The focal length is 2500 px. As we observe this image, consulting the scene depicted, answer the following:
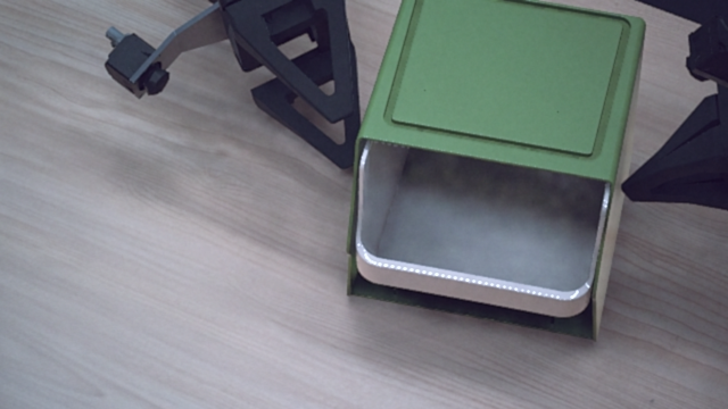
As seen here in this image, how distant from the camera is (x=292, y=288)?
1.443m

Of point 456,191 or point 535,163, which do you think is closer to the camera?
point 535,163

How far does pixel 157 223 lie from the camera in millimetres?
1473

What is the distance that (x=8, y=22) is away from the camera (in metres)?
1.573

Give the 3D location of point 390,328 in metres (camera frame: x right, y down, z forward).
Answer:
(0.015, 0.071, 1.425)

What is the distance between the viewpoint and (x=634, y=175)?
4.595ft

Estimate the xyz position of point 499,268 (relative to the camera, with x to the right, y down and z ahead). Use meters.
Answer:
(0.078, 0.037, 1.439)

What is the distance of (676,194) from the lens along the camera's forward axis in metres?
1.402

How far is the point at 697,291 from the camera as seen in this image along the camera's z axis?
1443 mm

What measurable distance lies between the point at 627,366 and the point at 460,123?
0.175 m

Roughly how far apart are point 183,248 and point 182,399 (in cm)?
10.7

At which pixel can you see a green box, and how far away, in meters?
(495,98), 1.367 meters

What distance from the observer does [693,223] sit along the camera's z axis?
1.474 meters

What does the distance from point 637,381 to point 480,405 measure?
9.0 cm

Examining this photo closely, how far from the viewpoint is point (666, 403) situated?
54.86 inches

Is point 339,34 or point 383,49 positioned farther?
point 383,49

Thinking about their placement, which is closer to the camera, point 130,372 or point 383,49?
point 130,372

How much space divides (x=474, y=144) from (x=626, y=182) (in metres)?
0.107
